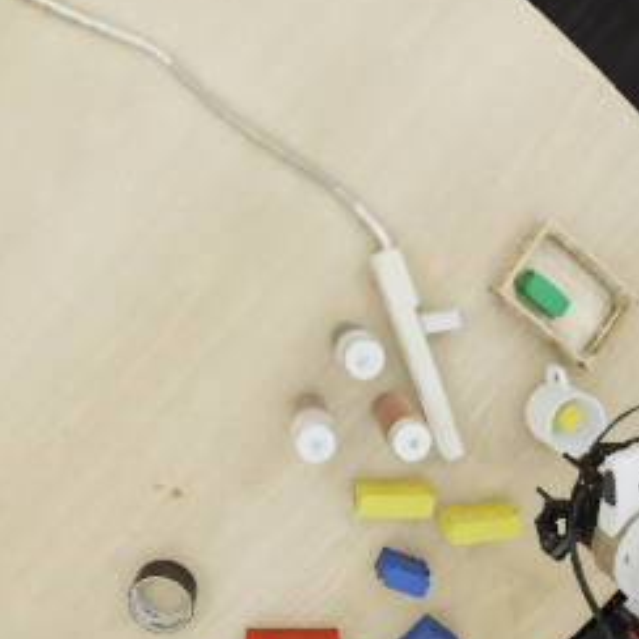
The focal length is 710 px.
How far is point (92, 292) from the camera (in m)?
0.869
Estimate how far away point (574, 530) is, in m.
0.592
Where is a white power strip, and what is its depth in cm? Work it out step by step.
Pixel: (399, 286)
Edge pixels: (383, 251), (457, 458)
Apparent span = sqrt((457 - 383)^2 + (458 - 251)^2) = 220 px
True span: about 26.4 cm
Distance = focal length * true span / apparent span = 710 * 26.4 / 220 = 85.2 cm
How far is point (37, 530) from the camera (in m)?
0.913
